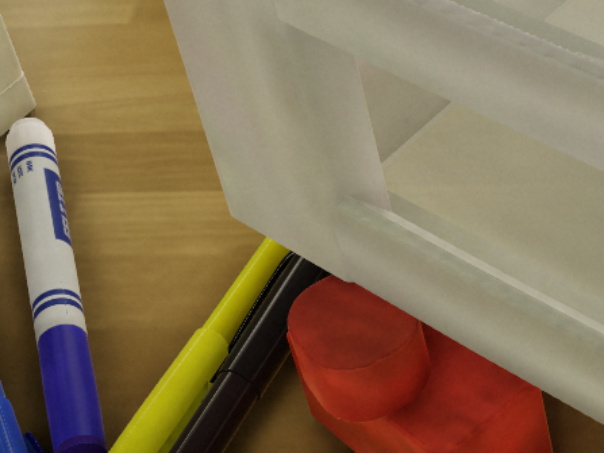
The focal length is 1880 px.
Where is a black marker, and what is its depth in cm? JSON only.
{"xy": [210, 423], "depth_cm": 47.8}
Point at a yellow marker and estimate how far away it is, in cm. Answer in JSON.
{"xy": [246, 281], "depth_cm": 51.7}
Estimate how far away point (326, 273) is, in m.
0.514
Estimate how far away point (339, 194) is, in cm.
43.4
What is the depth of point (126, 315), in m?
0.529
